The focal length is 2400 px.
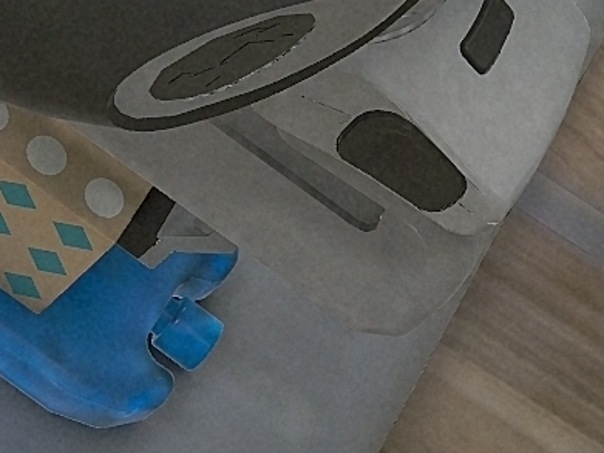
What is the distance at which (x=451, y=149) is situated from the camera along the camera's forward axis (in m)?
0.533

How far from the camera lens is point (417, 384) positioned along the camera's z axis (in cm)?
78.4

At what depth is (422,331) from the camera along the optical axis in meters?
0.765

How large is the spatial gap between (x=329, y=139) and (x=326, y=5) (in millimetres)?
125

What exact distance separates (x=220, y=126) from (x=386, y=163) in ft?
0.188

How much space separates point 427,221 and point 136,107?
15.1 cm

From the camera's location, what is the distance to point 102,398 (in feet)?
2.218

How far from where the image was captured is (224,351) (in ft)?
2.380

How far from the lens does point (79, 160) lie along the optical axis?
633 millimetres

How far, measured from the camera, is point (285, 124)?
1.774 feet

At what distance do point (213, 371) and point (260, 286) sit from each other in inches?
1.37

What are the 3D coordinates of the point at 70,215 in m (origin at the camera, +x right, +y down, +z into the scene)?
(-0.061, -0.003, 0.628)

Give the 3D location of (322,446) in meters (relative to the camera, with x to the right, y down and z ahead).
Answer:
(0.006, 0.067, 0.729)

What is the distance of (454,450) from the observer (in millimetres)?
780

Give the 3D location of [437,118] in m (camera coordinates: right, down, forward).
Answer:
(0.030, -0.024, 0.531)

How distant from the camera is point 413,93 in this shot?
528mm

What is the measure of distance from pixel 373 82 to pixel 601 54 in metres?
0.371

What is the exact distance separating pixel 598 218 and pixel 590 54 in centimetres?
5.8
